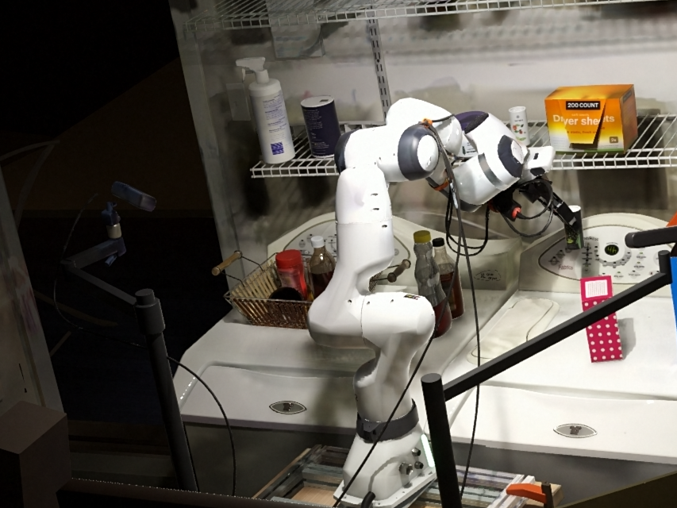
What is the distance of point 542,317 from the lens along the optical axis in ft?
12.810

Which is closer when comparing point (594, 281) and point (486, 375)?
point (486, 375)

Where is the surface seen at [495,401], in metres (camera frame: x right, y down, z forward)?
(0.333, 0.312, 3.663)

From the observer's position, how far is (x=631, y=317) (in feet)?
12.643

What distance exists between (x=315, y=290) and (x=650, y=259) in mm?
792

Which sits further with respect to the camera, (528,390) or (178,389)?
(178,389)

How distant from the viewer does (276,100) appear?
13.937ft

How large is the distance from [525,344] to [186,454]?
2.521 ft

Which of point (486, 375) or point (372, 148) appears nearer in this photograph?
point (486, 375)

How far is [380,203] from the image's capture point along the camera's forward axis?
3277 millimetres

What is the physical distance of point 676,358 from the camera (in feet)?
11.909

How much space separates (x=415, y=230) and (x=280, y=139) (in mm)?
403

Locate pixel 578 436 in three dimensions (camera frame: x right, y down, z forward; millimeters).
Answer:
(491, 373, 3524)

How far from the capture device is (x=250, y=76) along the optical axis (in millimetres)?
4595

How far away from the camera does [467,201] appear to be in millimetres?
3677

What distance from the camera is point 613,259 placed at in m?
3.976

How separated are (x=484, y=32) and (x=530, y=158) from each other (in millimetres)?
627
